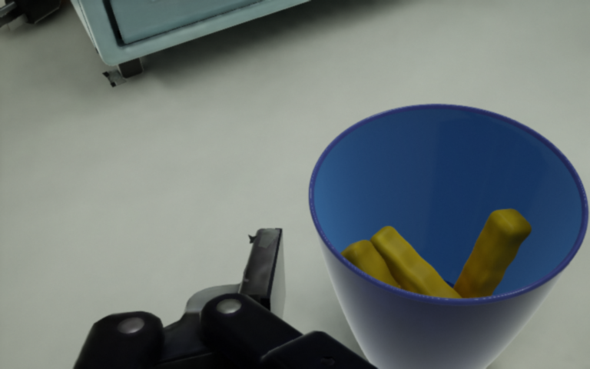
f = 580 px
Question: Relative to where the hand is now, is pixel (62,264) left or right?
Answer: left

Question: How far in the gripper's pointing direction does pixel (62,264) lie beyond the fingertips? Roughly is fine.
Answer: 3 in

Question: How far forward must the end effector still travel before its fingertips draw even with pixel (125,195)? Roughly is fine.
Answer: 4 in

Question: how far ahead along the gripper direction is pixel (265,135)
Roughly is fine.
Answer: 6 in

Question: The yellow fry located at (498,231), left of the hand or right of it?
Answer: right

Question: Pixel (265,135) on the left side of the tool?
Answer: yes

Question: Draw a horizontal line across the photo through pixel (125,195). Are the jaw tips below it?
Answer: yes

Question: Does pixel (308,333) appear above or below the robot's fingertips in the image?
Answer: below

